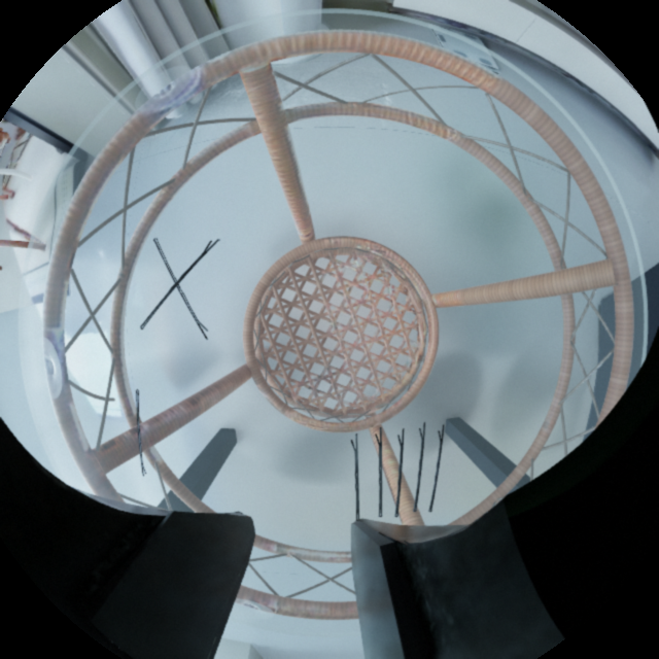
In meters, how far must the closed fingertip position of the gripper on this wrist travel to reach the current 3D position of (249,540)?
0.020

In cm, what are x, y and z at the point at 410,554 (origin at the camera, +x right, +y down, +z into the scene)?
(1.0, 2.7, 2.3)

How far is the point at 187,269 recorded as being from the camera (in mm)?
104

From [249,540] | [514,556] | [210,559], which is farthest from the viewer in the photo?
[249,540]

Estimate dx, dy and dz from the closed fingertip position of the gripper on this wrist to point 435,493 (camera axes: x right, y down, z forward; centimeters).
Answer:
(6.8, 2.5, 4.3)

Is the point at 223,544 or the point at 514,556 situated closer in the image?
the point at 514,556

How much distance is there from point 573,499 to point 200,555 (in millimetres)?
67

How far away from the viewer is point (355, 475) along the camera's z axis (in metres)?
0.116

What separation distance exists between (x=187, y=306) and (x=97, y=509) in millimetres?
99

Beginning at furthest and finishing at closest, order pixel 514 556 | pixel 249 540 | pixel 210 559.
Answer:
pixel 249 540, pixel 210 559, pixel 514 556

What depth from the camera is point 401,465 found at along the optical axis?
0.381ft

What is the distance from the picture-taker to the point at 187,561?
34 millimetres

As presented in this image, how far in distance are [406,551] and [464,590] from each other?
1.6cm

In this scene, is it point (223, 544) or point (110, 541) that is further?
point (223, 544)

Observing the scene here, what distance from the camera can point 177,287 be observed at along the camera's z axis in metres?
0.107

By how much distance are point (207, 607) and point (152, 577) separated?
0.087 feet

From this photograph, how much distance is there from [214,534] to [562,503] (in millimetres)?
69

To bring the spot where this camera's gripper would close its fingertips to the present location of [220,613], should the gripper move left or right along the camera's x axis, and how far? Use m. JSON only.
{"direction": "left", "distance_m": 0.018}

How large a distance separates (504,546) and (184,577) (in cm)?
5.8

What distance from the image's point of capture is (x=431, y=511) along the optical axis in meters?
0.119

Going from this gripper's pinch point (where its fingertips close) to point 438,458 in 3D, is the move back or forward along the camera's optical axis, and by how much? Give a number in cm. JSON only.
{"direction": "forward", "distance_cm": 4.1}

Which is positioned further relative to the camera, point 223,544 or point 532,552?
point 223,544

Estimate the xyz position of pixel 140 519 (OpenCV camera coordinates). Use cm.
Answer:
(-3.2, 3.2, 2.9)

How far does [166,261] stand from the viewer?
0.106 m

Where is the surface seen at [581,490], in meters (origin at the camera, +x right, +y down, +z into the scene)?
(0.026, 0.017, 0.015)

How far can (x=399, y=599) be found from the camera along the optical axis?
2.0cm

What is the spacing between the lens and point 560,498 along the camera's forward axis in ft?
0.058
